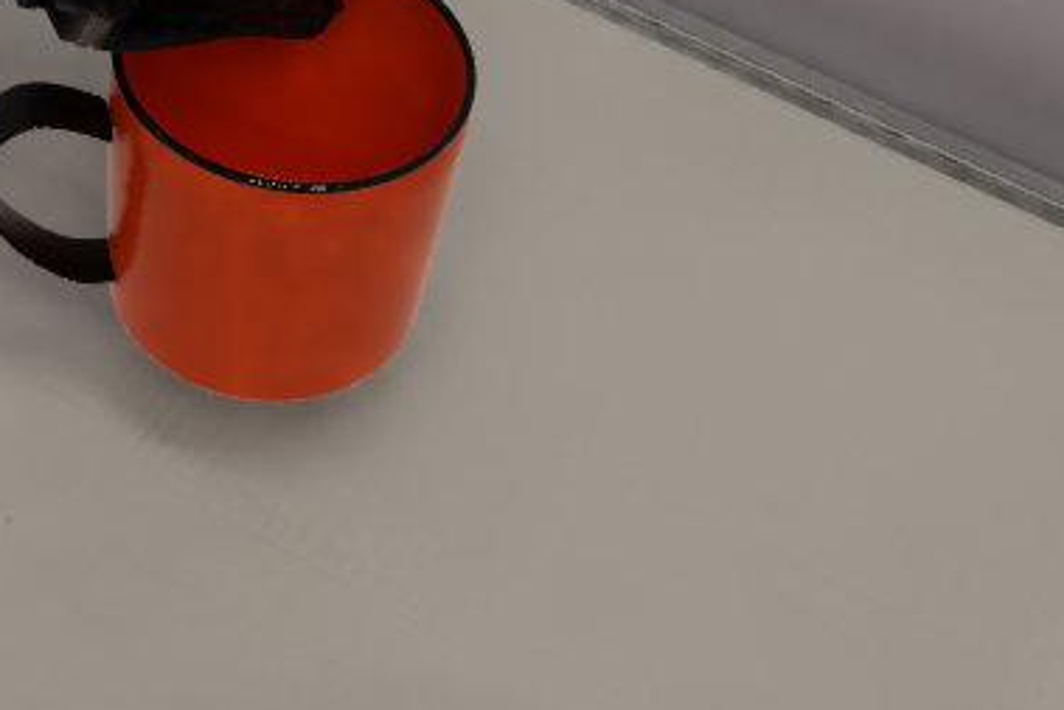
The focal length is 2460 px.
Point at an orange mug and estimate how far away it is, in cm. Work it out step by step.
Position in the image: (341, 172)
Edges: (81, 283), (473, 98)
Size in pixels = √((473 − 81)² + (283 − 98)²) = 433 px
Real size ≈ 11.2 cm
Distance from the camera = focal length × real size ÷ size in pixels = 2460 × 11.2 ÷ 433 = 63.6 cm
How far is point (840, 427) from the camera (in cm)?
71.7
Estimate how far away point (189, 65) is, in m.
0.649
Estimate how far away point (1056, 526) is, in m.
0.708
